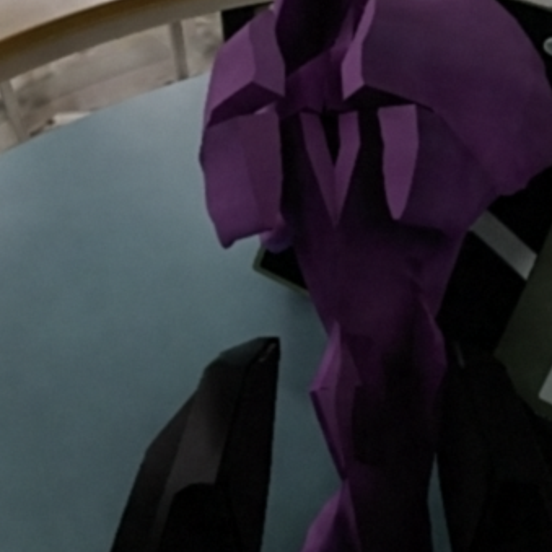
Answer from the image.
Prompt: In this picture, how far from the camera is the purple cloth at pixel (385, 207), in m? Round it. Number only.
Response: 0.07

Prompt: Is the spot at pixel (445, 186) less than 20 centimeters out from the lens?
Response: Yes.

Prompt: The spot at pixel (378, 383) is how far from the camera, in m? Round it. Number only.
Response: 0.07

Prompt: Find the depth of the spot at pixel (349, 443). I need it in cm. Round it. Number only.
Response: 7

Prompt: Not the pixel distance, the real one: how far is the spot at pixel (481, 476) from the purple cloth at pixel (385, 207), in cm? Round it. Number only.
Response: 4

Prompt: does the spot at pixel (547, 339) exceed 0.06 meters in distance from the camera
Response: Yes.

